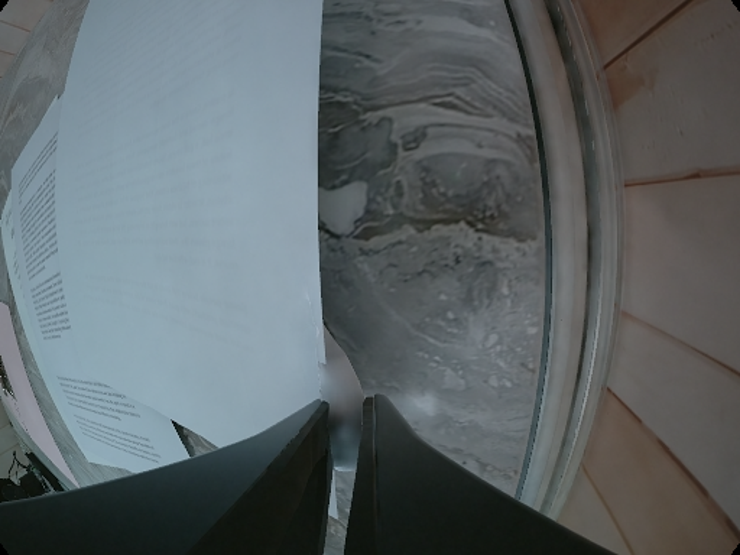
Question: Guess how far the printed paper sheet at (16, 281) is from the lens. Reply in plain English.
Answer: Its depth is about 6.9 inches.

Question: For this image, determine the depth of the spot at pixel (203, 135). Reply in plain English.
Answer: It's roughly 3.2 inches from the lens.

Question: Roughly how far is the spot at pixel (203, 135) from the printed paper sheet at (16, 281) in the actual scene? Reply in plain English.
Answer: It's about 13.0 inches.

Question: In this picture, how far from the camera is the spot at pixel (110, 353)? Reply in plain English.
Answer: The spot at pixel (110, 353) sits about 5.4 inches away.

